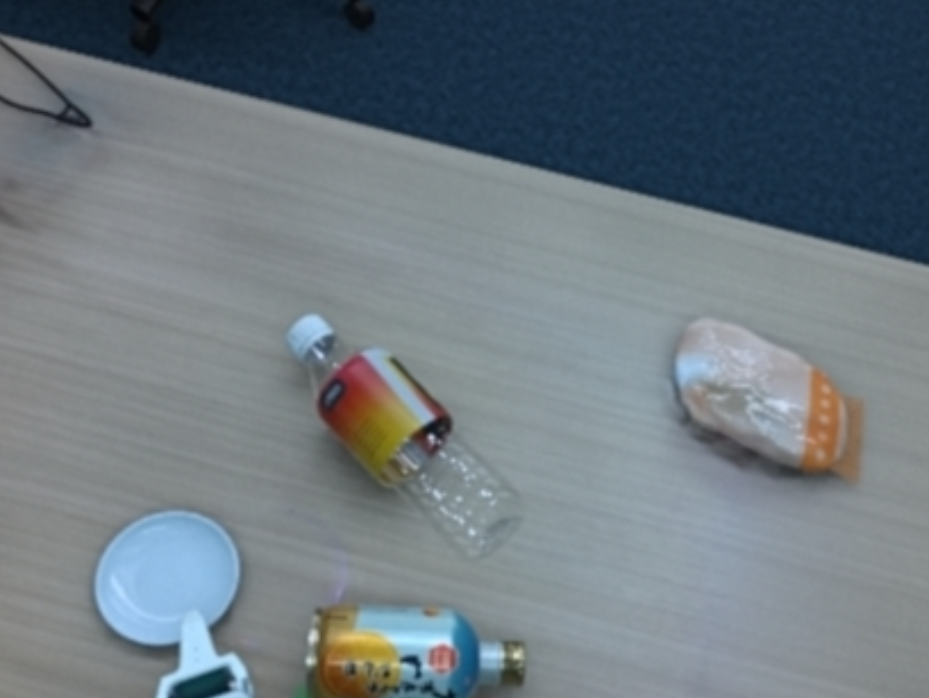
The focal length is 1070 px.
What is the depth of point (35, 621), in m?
0.688
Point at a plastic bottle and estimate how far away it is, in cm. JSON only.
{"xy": [419, 455], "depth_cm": 70.8}
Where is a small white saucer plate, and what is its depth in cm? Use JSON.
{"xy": [187, 567], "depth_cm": 71.1}
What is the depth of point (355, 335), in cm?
81.6
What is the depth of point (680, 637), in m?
0.731
